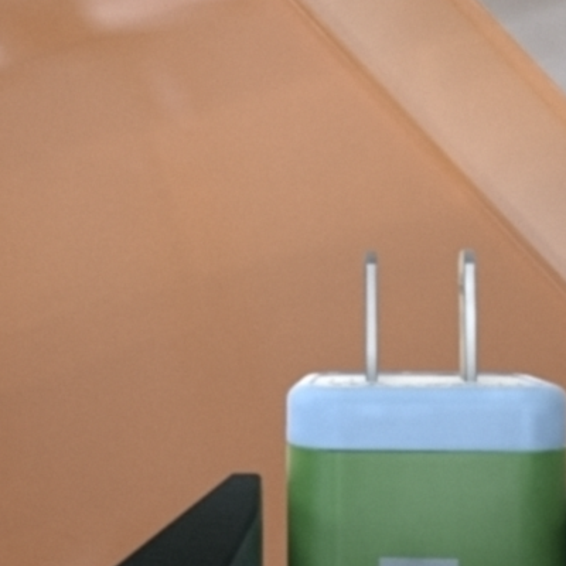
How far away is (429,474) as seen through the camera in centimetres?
9.3

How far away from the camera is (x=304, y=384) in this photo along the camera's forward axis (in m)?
0.100

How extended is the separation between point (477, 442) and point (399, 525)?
1.2 cm

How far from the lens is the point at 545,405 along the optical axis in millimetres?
93

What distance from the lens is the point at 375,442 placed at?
9.4 cm

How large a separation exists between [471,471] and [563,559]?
1.4cm

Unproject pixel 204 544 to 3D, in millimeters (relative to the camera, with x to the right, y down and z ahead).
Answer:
(-8, 25, 84)

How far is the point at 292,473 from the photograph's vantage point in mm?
98

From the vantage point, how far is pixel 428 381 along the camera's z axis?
110 millimetres

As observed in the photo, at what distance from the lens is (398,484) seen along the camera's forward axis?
0.093 m

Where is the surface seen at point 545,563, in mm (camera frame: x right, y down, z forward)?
(28, 30, 92)

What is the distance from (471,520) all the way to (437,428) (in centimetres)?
1.0

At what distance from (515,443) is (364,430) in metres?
0.016

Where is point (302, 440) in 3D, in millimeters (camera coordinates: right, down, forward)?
(2, 18, 96)

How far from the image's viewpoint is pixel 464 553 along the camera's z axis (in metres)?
0.092

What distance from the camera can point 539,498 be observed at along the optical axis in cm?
9.2
